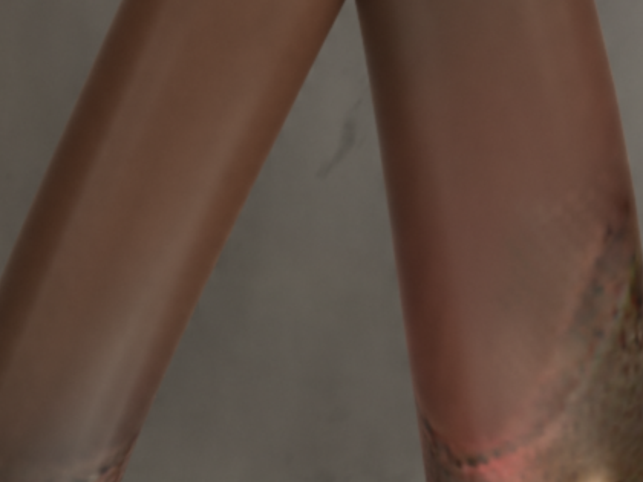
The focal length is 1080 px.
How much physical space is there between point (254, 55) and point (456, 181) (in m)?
0.012

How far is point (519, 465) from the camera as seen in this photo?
0.065 m

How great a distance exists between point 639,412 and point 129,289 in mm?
30

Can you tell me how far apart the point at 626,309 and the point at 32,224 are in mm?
34

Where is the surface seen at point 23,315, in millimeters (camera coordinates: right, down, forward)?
(-17, 4, 61)

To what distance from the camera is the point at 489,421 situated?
64mm

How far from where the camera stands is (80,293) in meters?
0.060

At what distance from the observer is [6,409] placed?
0.207ft

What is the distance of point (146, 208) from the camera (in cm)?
5.8

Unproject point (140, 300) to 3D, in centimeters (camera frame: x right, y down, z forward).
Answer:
(-1.0, 0.3, 6.0)

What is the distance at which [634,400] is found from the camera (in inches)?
2.53

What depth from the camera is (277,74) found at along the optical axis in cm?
5.6

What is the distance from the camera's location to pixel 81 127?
57mm
